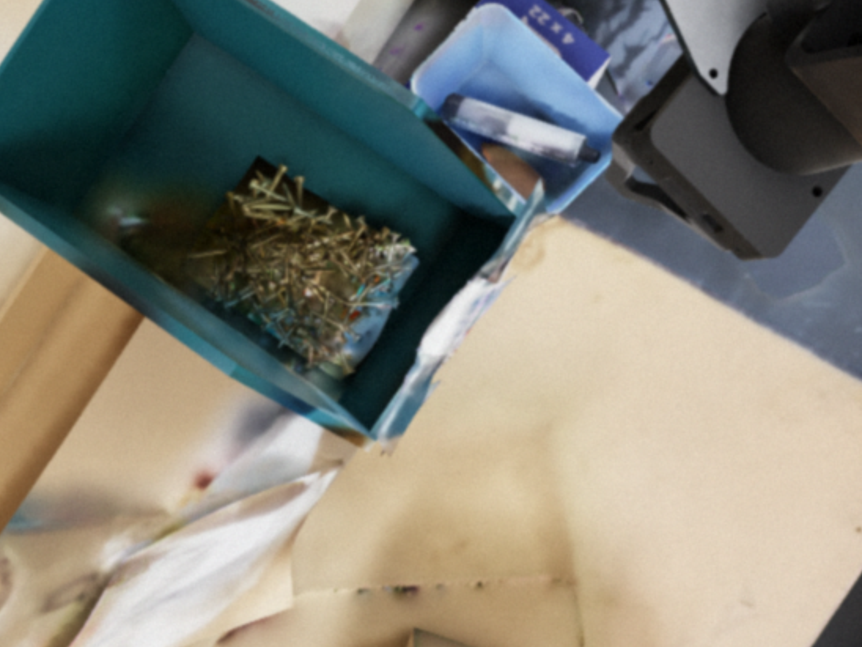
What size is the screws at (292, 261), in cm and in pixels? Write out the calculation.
True span ≈ 10.7 cm
Edge pixels: (215, 212), (385, 321)
Apparent span = √((385 - 215)² + (321 - 212)²) = 202 px
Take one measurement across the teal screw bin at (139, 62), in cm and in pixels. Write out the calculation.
True span ≈ 13.0 cm
Edge pixels: (146, 316), (330, 39)
Apparent span = √((330 - 146)² + (316 - 39)²) = 333 px
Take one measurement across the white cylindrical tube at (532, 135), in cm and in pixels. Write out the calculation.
True span ≈ 6.7 cm
Edge pixels: (486, 120), (600, 158)
Apparent span = √((600 - 486)² + (158 - 120)²) = 120 px
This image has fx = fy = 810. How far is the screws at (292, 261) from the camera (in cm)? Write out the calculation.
Depth = focal length × true span / apparent span = 810 × 10.7 / 202 = 42.9 cm
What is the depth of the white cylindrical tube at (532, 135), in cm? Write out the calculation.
Depth = focal length × true span / apparent span = 810 × 6.7 / 120 = 45.2 cm
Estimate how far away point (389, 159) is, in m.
0.42
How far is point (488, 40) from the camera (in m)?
0.46
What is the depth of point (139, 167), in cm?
44.0
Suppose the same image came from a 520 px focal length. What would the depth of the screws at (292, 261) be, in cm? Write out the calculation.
Depth = focal length × true span / apparent span = 520 × 10.7 / 202 = 27.5 cm
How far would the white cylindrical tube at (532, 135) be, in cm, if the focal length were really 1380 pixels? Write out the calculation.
Depth = focal length × true span / apparent span = 1380 × 6.7 / 120 = 77.0 cm
